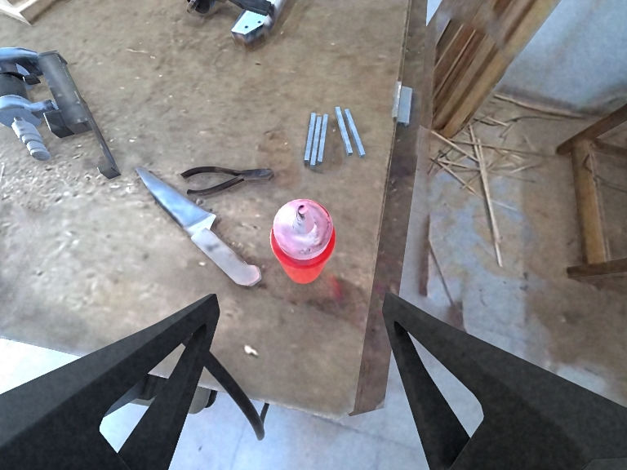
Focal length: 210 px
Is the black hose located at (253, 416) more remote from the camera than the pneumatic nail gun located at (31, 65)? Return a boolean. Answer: false
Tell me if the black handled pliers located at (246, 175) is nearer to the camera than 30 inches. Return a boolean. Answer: true
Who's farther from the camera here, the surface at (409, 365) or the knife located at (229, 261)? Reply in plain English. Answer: Of the pair the surface at (409, 365) and the knife located at (229, 261), the one farther out is the knife located at (229, 261).
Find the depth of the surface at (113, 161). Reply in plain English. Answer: The estimated depth of the surface at (113, 161) from the camera is 35.7 centimetres.
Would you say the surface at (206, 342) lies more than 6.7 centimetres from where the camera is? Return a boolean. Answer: true
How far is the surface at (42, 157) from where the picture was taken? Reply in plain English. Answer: The surface at (42, 157) sits 34.3 centimetres from the camera.
